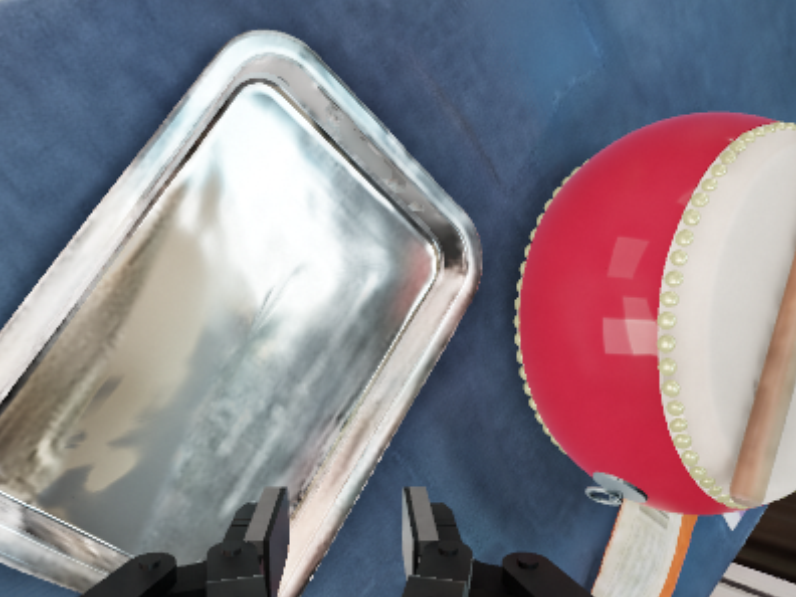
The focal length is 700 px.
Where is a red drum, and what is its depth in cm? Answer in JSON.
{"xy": [618, 304], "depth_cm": 34.3}
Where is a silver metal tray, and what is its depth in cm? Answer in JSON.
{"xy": [185, 344], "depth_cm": 31.8}
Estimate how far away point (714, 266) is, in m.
0.33
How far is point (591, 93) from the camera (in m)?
0.45
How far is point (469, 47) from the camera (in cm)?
39.5
